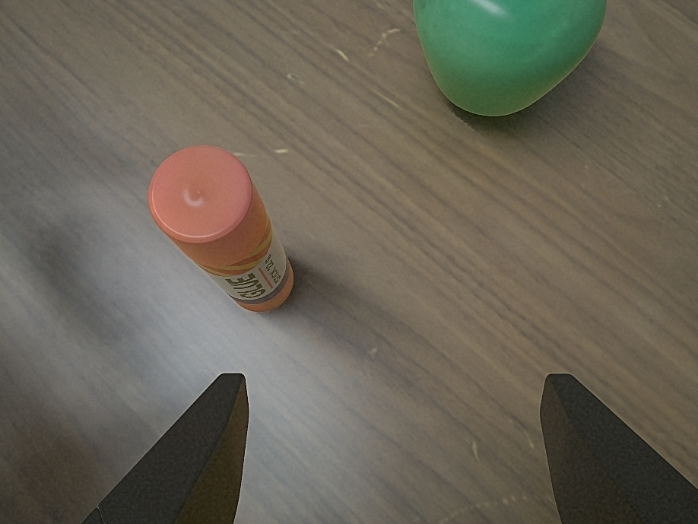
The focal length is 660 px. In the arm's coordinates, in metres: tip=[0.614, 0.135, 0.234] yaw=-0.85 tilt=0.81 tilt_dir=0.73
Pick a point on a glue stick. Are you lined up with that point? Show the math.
Glue stick: pixel (253, 276)
Spot straight below the gripper: (379, 413)
Error right in the picture ≈ -0.041 m
Error up in the picture ≈ 0.041 m
Picture right, in the arm's axes = (cos(yaw), sin(yaw)) = (cos(-0.85), sin(-0.85)) = (0.660, -0.751)
Picture up, in the arm's axes = (-sin(yaw), cos(yaw)) = (0.751, 0.660)
Move = error right * picture right + error up * picture up = -0.041 * (0.660, -0.751) + 0.041 * (0.751, 0.660) = (0.004, 0.058) m
Goal = tip + move = (0.614, 0.135) + (0.004, 0.058) = (0.618, 0.193) m
Length of the move = sqrt(0.004^2 + 0.058^2) = 0.058 m
Lined up (within 0.02 m)? 0.058 >= 0.02, so no
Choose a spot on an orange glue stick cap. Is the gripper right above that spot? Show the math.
Orange glue stick cap: pixel (202, 203)
Spot straight below the gripper: (379, 413)
Error right in the picture ≈ -0.047 m
Error up in the picture ≈ 0.049 m
Picture right, in the arm's axes = (cos(yaw), sin(yaw)) = (cos(-0.85), sin(-0.85)) = (0.660, -0.751)
Picture up, in the arm's axes = (-sin(yaw), cos(yaw)) = (0.751, 0.660)
Move = error right * picture right + error up * picture up = -0.047 * (0.660, -0.751) + 0.049 * (0.751, 0.660) = (0.006, 0.068) m
Goal = tip + move = (0.614, 0.135) + (0.006, 0.068) = (0.620, 0.203) m
Length of the move = sqrt(0.006^2 + 0.068^2) = 0.068 m
Lined up (within 0.02 m)? 0.068 >= 0.02, so no
